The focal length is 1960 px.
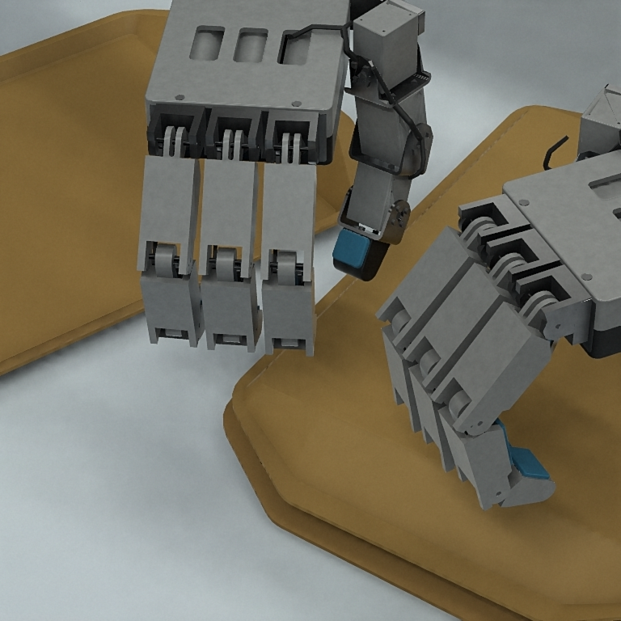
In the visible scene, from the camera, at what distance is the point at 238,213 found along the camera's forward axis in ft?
3.359

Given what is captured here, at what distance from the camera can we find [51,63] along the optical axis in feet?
4.915

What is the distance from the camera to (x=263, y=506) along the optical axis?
114.8 centimetres

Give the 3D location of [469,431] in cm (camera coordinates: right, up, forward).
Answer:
(7.6, -5.8, 94.3)

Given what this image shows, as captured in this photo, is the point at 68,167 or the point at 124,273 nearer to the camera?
the point at 124,273

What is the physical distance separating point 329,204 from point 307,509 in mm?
303

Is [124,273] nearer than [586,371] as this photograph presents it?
No

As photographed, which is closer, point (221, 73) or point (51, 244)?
point (221, 73)

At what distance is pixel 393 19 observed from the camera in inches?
42.63

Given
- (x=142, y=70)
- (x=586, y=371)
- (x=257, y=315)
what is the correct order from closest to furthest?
1. (x=257, y=315)
2. (x=586, y=371)
3. (x=142, y=70)

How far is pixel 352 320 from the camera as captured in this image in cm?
121.1

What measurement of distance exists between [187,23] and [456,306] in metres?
0.251

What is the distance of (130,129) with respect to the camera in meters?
1.434

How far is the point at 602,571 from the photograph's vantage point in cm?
106.7

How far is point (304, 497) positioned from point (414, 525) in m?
0.067

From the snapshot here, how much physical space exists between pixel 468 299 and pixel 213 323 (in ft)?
0.549

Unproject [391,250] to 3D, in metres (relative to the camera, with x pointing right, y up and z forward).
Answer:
(0.052, 0.039, 1.264)

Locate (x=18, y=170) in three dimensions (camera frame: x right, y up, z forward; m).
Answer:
(-0.208, 0.100, 1.400)

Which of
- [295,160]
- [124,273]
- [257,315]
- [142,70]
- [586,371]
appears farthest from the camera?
[142,70]

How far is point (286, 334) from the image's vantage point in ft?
3.485

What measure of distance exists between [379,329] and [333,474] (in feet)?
0.365

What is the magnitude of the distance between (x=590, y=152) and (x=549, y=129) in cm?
34.8

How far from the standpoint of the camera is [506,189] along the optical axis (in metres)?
0.982
